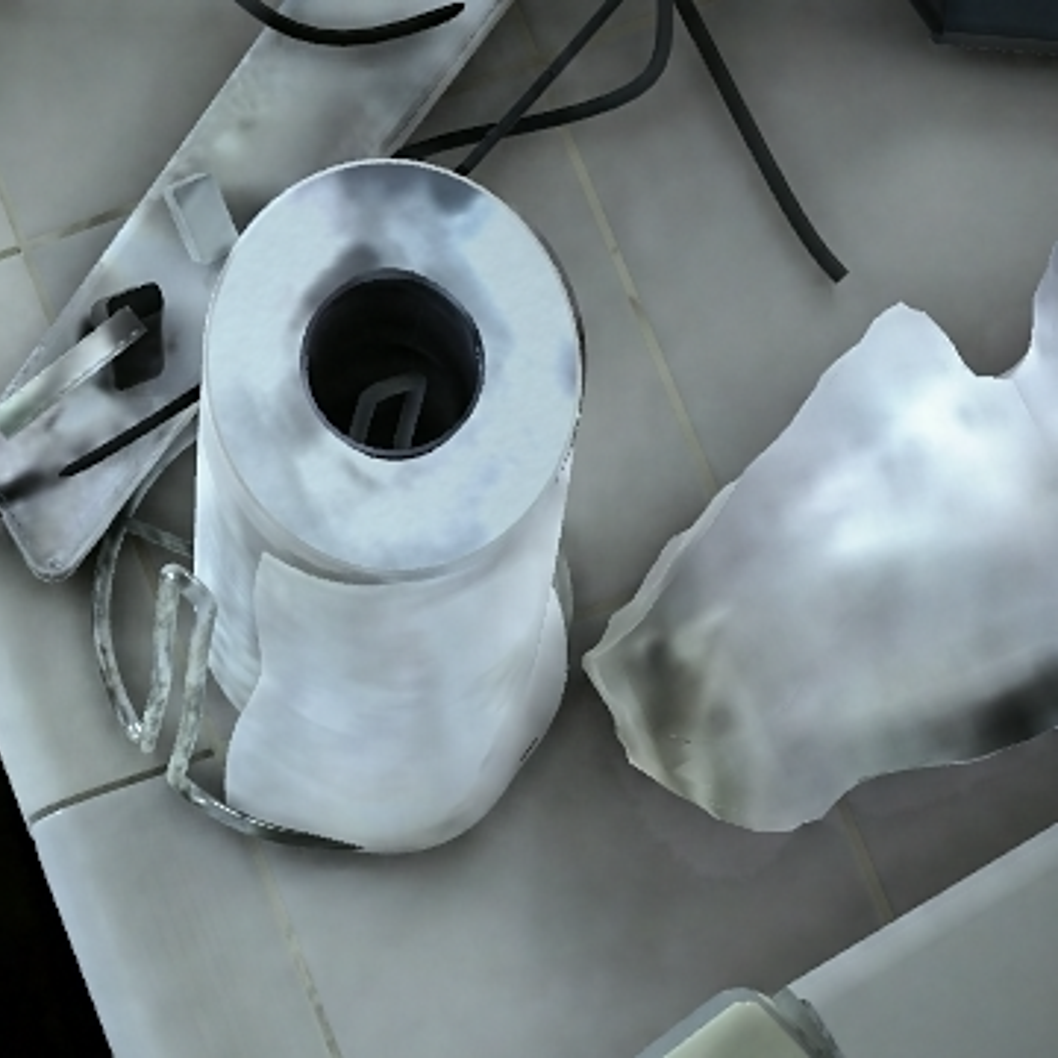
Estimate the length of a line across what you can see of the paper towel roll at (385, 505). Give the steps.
True size ≈ 8.8 cm
Endpoints: (196, 495), (563, 516)
Apparent size = sqrt((563 - 196)^2 + (516 - 495)^2) = 368 px
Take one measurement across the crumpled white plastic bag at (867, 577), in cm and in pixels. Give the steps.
True size ≈ 10.4 cm
Endpoints: (802, 409), (940, 763)
Apparent size = sqrt((940 - 802)^2 + (763 - 409)^2) = 380 px
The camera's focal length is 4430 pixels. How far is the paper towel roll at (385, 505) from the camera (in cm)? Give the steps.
Depth = focal length * true size / apparent size = 4430 * 8.8 / 368 = 105.9 cm
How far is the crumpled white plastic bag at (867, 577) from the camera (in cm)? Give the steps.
Depth = focal length * true size / apparent size = 4430 * 10.4 / 380 = 121.2 cm
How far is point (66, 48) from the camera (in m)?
1.26
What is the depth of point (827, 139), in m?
1.25
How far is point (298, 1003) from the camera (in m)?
1.21
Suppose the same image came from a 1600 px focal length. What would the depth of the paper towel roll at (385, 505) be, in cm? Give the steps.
Depth = focal length * true size / apparent size = 1600 * 8.8 / 368 = 38.3 cm
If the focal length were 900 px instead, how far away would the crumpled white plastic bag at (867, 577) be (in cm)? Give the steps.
Depth = focal length * true size / apparent size = 900 * 10.4 / 380 = 24.6 cm
